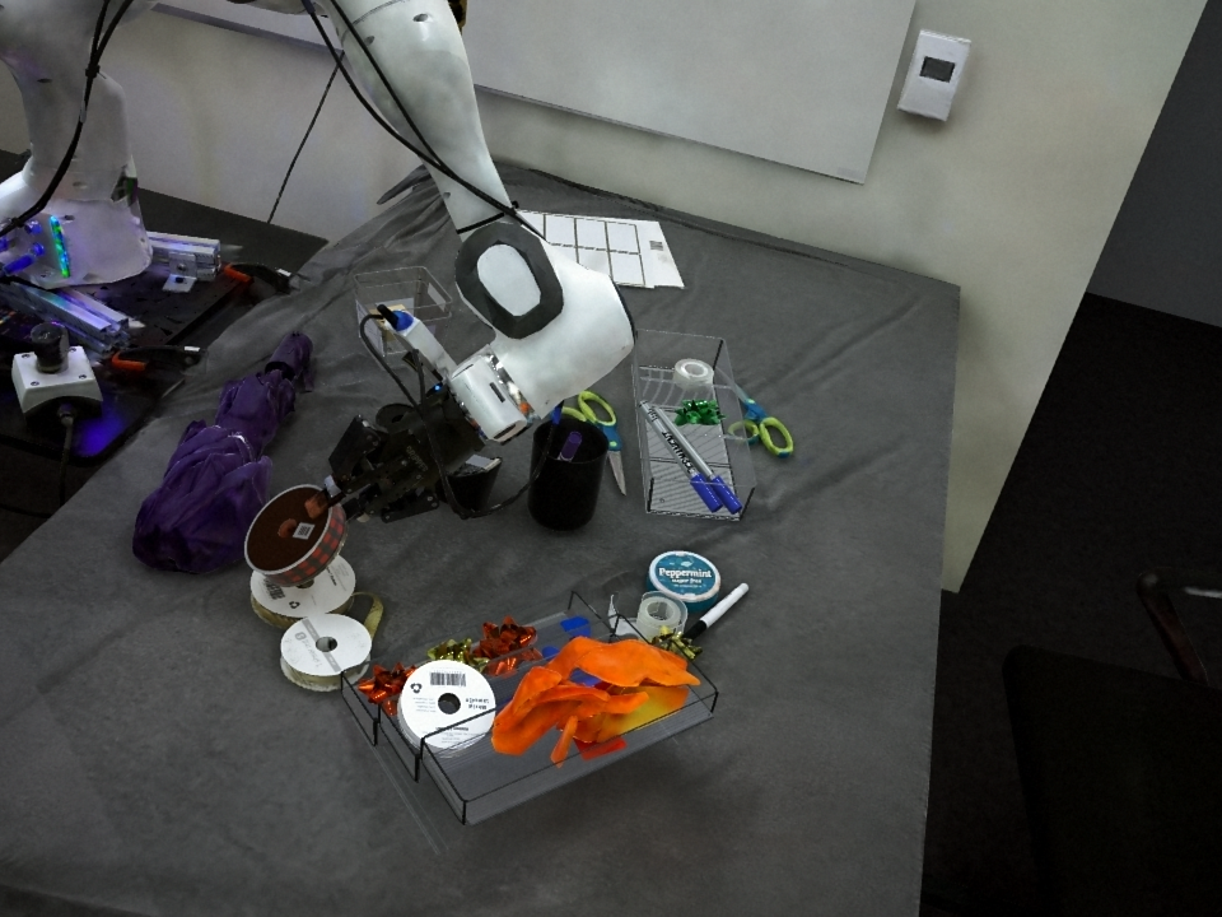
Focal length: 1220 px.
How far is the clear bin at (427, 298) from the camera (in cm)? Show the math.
True size ≈ 10.7 cm
Edge pixels: (360, 300), (445, 289)
Size in the image = √((445 - 360)² + (300 - 289)²) = 86 px
Depth = focal length × true size / size in the image = 1220 × 10.7 / 86 = 151.8 cm
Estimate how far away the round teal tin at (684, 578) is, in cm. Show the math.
True size ≈ 8.0 cm
Edge pixels: (652, 561), (717, 596)
Size in the image = √((717 - 652)² + (596 - 561)²) = 74 px
Depth = focal length × true size / size in the image = 1220 × 8.0 / 74 = 131.9 cm
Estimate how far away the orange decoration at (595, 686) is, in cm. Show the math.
True size ≈ 17.3 cm
Edge pixels: (492, 732), (672, 653)
Size in the image = √((672 - 492)² + (732 - 653)²) = 197 px
Depth = focal length × true size / size in the image = 1220 × 17.3 / 197 = 107.1 cm
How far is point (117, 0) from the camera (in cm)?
135.0
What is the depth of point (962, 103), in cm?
189.3
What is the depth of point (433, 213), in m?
1.94
